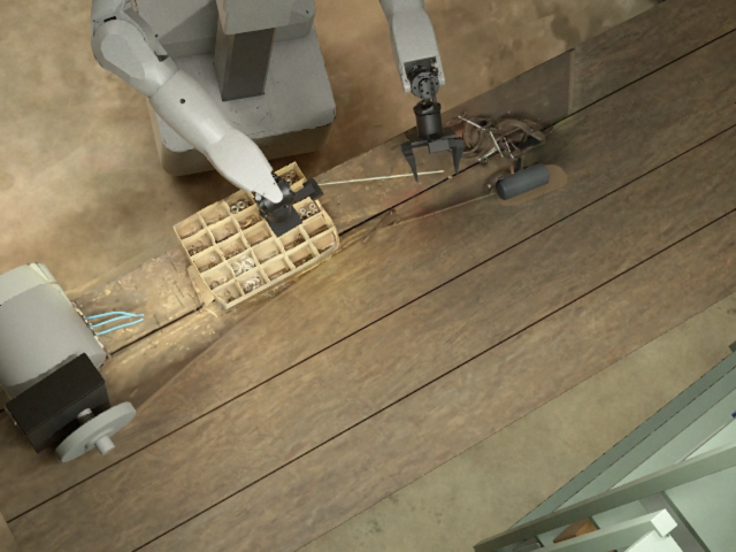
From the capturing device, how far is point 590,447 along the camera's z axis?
3.834m

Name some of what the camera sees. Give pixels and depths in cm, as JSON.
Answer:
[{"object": "large off-white cylinder", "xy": [55, 342], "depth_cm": 265.1}, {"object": "beige parts tray", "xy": [285, 258], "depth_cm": 297.1}, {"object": "curved brown metal bands", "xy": [508, 140], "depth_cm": 314.1}]

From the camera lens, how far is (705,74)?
330.1cm

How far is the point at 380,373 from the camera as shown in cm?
295.6

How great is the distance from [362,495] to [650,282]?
2.790ft

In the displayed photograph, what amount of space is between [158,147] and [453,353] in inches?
49.06

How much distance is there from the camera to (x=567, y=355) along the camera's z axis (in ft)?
9.960

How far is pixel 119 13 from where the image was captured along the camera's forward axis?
2.643 meters

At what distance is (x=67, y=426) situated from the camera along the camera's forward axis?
273.6cm

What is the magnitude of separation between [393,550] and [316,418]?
35.36 inches

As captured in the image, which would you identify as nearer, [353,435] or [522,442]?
[353,435]

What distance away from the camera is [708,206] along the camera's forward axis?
3.199 m

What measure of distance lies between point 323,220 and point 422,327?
1.089ft

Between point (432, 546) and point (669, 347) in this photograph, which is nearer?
point (432, 546)

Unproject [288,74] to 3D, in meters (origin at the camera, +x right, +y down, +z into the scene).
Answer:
(-0.226, -0.570, 3.758)

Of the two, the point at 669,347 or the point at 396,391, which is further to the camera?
the point at 669,347

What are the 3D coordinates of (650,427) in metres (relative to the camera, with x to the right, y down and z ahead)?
(0.798, 0.428, 3.763)

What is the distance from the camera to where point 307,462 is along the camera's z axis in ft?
9.431
